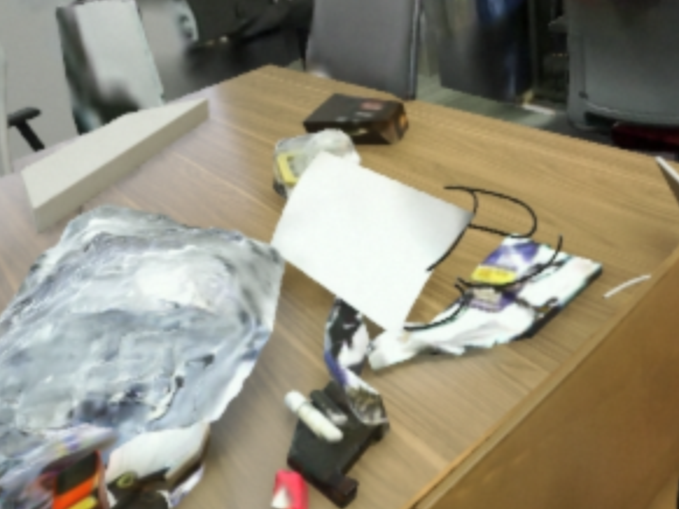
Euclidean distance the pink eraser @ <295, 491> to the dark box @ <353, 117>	35.0 inches.
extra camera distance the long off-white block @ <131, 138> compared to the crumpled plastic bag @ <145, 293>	36.9 inches.
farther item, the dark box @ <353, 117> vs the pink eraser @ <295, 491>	The dark box.
